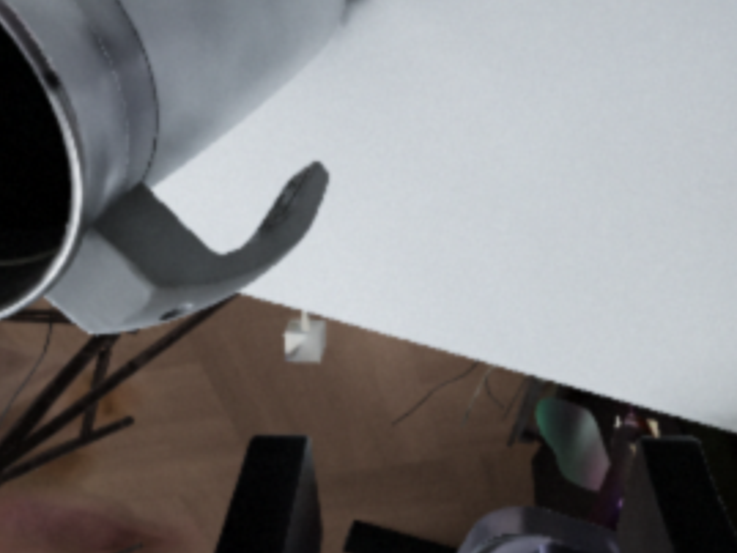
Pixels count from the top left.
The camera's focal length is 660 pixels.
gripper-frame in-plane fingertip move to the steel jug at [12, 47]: 0.144 m to the left / 0.019 m up
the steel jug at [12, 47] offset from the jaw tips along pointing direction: 0.158 m
